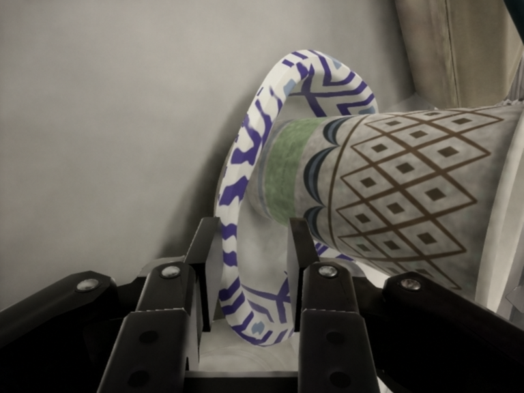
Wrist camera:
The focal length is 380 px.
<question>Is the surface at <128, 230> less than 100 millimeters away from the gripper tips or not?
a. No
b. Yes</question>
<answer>b</answer>
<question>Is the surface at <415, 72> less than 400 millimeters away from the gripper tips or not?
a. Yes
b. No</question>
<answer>a</answer>
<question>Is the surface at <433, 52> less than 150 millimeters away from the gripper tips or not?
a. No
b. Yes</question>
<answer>a</answer>
